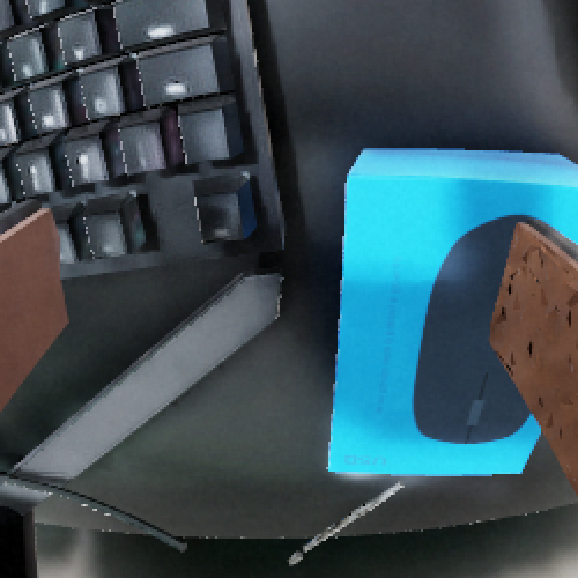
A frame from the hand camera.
- depth reading for the black keyboard near (130, 126): 12.9cm
- depth to point (82, 156): 13.2cm
- Distance (point (3, 234), the black keyboard near (130, 126)): 7.4cm
- point (70, 301) vs point (401, 331) nearer: Point (401, 331)
- point (264, 512) z-depth: 28.4cm
